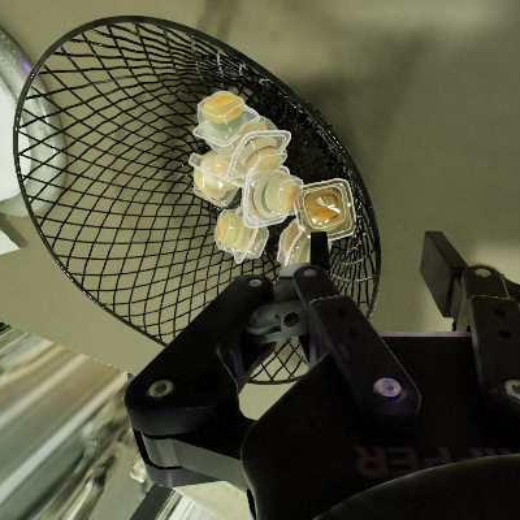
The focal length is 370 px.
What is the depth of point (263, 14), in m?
0.222
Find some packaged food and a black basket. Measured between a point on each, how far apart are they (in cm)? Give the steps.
Packaged food: pixel (269, 195), depth ~ 23.3 cm
Black basket: pixel (356, 177), depth ~ 13.7 cm
Difference in the image plane ~ 4.2 cm
Depth difference = 23.3 - 13.7 = 9.6 cm
Distance = sqrt(difference in the image plane**2 + depth difference**2) = sqrt(4.2**2 + 9.6**2) = 10.5 cm
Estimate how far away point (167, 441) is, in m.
0.078
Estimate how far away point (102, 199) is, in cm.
33.1
